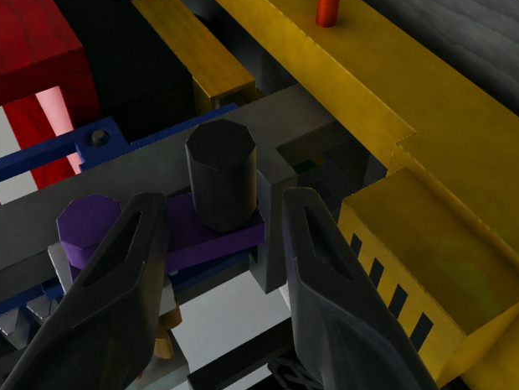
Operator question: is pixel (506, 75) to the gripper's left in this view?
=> No.
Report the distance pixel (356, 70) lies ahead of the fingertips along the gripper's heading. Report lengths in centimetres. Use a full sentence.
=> Along the gripper's pointing direction, pixel (356, 70) lies ahead of the fingertips by 3.5 cm.
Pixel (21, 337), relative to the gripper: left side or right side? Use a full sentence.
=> To bring the tool in line with pixel (21, 337), nudge it left.
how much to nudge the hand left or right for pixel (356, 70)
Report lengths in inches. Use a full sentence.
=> Relative to the jaws, the side-to-side position of pixel (356, 70) is 1.0 in right.
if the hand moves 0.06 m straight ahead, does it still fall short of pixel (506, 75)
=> No.
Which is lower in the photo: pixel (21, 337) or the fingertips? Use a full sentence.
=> In the photo, pixel (21, 337) appears lower than the fingertips.
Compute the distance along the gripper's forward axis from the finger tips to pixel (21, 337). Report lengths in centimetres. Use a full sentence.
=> In the pointing direction, the distance still to close between the jaws and pixel (21, 337) is 0.5 cm.
